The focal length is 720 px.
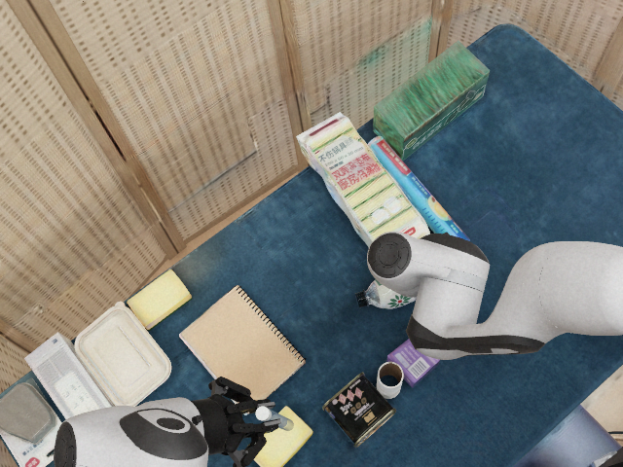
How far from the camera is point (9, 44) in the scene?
127.8 centimetres

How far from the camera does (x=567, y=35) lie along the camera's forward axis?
75.48 inches

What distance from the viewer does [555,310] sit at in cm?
83.0

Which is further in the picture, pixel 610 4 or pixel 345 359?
pixel 610 4

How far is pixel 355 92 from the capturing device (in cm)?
216.1

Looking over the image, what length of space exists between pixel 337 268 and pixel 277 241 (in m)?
0.135

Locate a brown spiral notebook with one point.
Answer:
[240,327]

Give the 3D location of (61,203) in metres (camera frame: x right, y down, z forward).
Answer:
(-0.572, -0.068, 1.658)

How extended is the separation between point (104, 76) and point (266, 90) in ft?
1.722

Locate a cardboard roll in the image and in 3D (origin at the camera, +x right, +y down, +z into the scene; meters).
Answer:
(388, 391), at (0.137, 0.279, 1.277)

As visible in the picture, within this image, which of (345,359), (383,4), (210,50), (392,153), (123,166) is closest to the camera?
(345,359)

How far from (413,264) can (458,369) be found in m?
0.385

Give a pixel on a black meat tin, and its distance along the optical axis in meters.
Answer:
(369,406), 1.290 meters

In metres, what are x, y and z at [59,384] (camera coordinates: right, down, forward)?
(-0.461, 0.278, 1.326)

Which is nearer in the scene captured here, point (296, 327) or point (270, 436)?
point (270, 436)

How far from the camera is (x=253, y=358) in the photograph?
1371mm

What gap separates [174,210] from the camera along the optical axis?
2.088 metres

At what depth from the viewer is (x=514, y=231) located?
1456 mm

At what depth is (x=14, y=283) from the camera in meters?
1.681

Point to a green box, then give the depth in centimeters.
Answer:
[463,81], 149.1 centimeters

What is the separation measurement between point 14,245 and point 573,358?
119.3 centimetres
